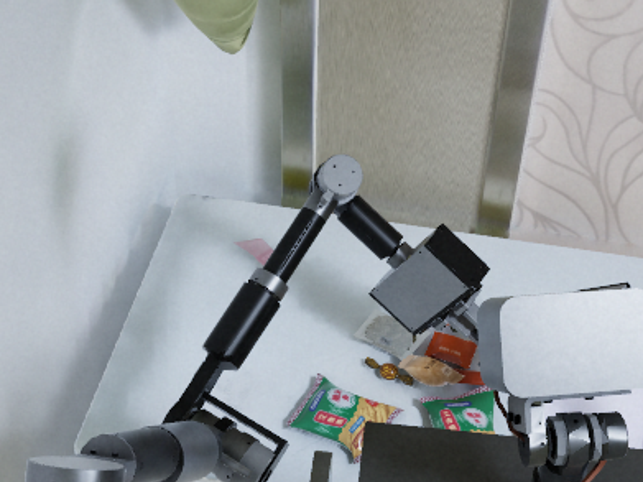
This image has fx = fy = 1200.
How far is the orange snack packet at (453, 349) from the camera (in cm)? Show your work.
Actual span ≈ 6.5 cm
Opposite edges: (429, 342), (473, 356)
Span in the image = √((473 - 429)² + (356 - 342)²) = 46 px
Distance = focal length × actual span / span in the image = 1200 × 6.5 / 46 = 169.6 cm
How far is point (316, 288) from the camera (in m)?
1.801
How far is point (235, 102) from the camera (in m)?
1.990
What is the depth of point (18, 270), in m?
1.551
